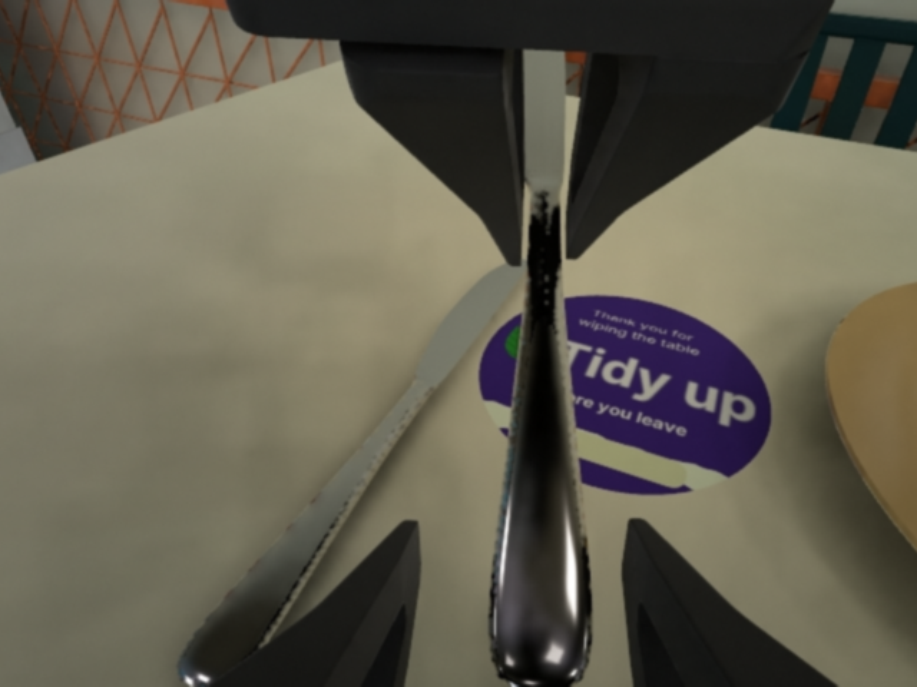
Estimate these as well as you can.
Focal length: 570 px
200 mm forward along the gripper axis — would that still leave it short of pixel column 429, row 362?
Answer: No
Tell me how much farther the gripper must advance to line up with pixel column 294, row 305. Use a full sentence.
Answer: The axial distance from the jaws to pixel column 294, row 305 is 16.6 cm.
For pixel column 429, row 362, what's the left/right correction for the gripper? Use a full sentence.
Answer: Measured sideways from the fingers, the position of pixel column 429, row 362 is 4.0 cm left.
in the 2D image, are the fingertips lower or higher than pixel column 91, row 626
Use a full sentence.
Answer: The fingertips are higher in the 2D image.
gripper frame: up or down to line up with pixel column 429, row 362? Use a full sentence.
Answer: To aim directly at pixel column 429, row 362, the end effector must shift, in its own frame, down.
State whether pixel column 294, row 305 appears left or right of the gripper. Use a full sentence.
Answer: Pixel column 294, row 305 is positioned to the gripper's left.
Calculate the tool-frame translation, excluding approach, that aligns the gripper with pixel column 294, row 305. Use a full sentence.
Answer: The sideways and vertical offset from the gripper's axis to pixel column 294, row 305 is 10.9 cm left and 1.5 cm down.
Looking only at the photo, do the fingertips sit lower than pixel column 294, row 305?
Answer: Yes.
